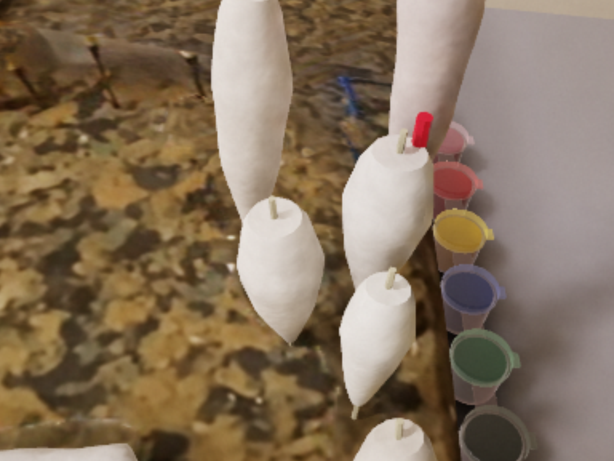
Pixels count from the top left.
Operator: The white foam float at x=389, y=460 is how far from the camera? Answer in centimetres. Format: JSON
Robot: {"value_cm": 11.1}
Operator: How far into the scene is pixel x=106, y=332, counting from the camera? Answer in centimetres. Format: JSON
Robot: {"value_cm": 17.7}
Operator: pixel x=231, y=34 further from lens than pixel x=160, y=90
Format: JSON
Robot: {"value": false}
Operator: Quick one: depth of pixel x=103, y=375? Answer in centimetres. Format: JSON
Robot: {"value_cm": 16.6}
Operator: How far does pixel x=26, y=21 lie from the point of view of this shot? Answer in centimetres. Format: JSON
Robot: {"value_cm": 28.6}
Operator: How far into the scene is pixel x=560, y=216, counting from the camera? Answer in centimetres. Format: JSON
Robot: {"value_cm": 29.7}
